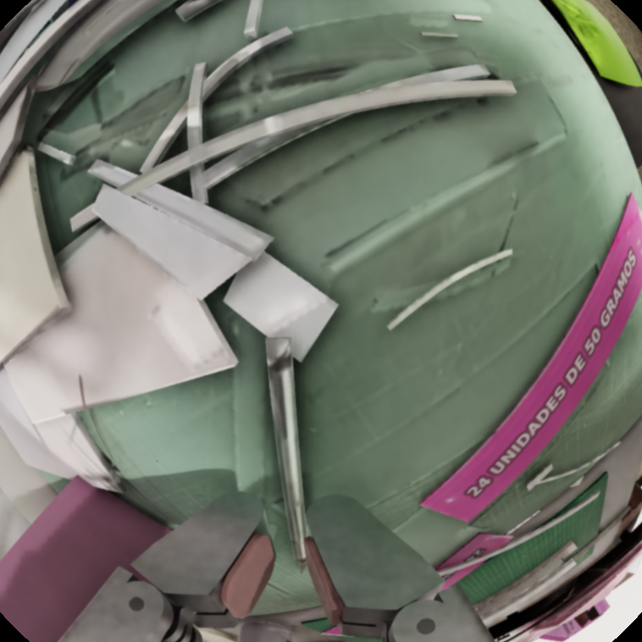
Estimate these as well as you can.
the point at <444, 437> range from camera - 12.1cm
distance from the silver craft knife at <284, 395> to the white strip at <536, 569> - 32.7cm
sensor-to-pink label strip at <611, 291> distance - 10.2cm
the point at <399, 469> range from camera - 12.5cm
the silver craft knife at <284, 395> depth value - 10.4cm
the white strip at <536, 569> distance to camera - 16.7cm
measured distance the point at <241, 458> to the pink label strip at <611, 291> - 20.3cm
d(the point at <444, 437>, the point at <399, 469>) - 2.6cm
